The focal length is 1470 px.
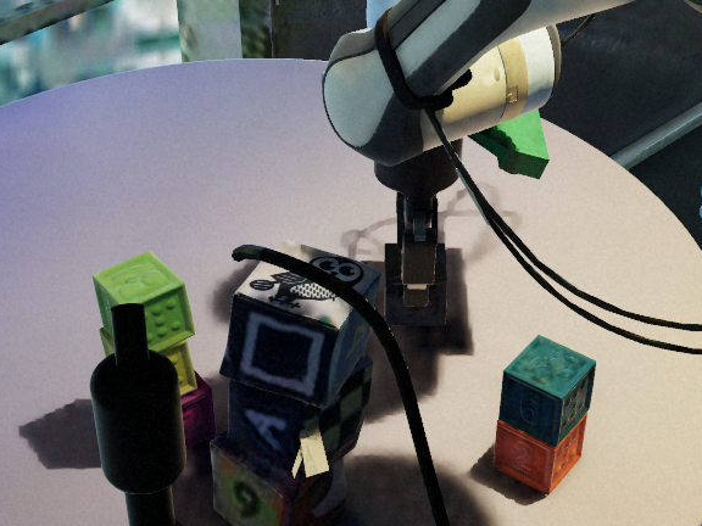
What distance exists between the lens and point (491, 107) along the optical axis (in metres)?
1.063

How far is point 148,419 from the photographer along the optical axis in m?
0.527

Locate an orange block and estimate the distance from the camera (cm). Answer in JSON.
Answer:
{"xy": [541, 471], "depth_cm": 117.9}

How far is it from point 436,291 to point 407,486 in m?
0.193

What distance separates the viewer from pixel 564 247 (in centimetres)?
143.8

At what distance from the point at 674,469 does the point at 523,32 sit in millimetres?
453

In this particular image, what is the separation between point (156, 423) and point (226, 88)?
46.04 inches

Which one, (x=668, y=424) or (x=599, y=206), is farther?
(x=599, y=206)

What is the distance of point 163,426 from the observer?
21.01 inches

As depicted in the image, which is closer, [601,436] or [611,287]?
[601,436]

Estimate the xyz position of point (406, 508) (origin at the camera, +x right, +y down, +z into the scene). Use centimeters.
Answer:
(4.4, 19.7, 117.9)

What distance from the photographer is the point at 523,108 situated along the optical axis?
1087 millimetres

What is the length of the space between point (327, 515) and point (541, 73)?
383 mm

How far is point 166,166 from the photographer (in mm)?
1551

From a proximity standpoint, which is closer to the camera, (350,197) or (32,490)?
(32,490)

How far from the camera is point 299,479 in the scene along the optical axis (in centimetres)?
108.9

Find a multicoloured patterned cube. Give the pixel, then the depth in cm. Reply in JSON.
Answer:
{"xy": [249, 507], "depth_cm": 112.8}

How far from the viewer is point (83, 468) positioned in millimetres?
1218

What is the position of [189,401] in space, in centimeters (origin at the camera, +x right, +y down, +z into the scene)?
(-13.1, 11.3, 120.1)

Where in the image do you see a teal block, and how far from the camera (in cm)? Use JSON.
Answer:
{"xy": [556, 403], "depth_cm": 112.9}
